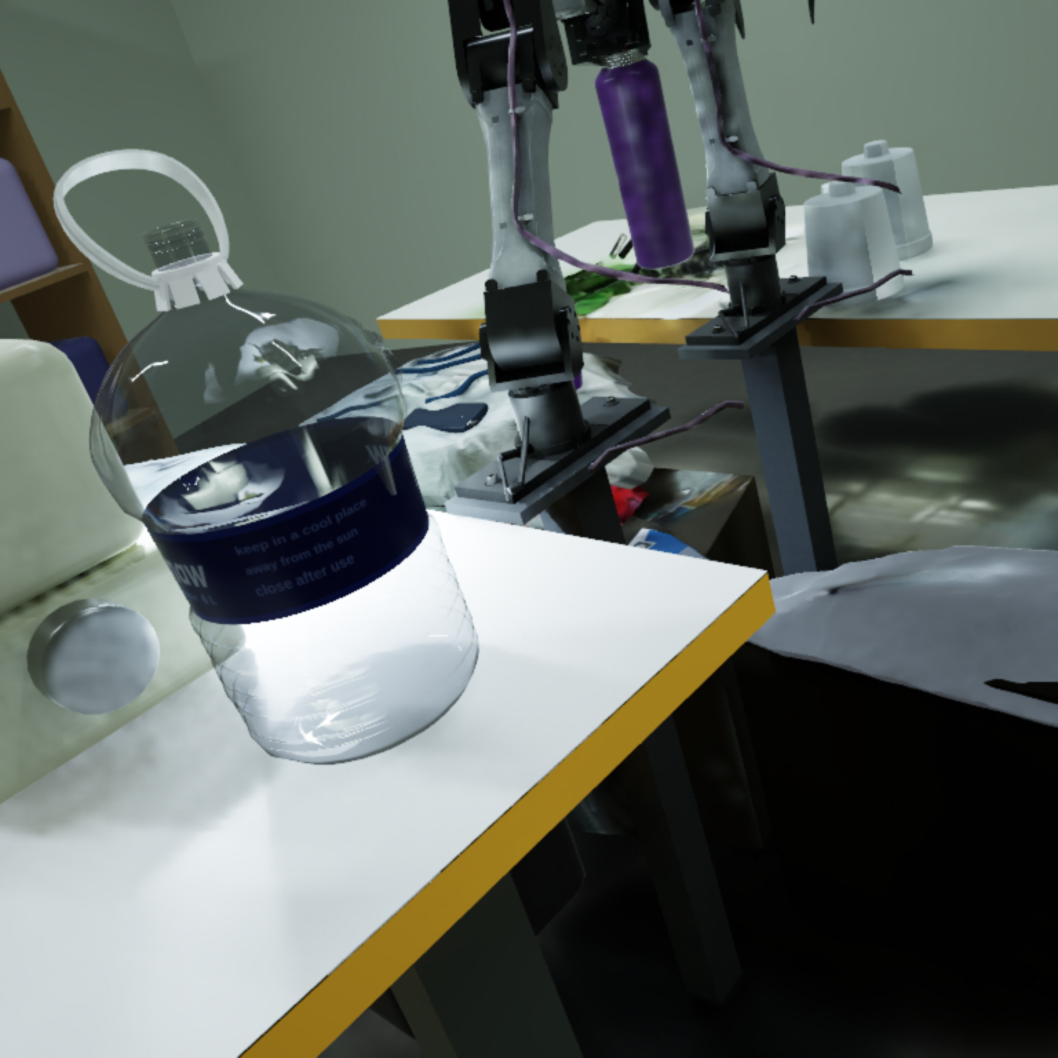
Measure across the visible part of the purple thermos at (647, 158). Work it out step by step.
Real span ≈ 8.7 cm
Endpoints: (614, 165), (674, 153)
Apparent span = sqrt((674 - 614)^2 + (165 - 153)^2) = 61 px
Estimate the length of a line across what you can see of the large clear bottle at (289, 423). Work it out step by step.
Real span ≈ 17.5 cm
Endpoints: (131, 516), (398, 361)
Apparent span = sqrt((398 - 131)^2 + (516 - 361)^2) = 309 px
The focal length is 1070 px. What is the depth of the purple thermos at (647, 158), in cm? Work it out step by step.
Distance = focal length * real span / apparent span = 1070 * 8.7 / 61 = 152.6 cm
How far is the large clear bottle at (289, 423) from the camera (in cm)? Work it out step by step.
Distance = focal length * real span / apparent span = 1070 * 17.5 / 309 = 60.6 cm
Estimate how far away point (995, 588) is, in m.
1.192
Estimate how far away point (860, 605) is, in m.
1.210
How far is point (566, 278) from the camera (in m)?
1.773
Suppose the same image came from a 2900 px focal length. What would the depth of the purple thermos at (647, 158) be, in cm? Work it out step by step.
Distance = focal length * real span / apparent span = 2900 * 8.7 / 61 = 413.6 cm
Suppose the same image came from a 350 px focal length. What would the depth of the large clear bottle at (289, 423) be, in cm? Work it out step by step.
Distance = focal length * real span / apparent span = 350 * 17.5 / 309 = 19.8 cm
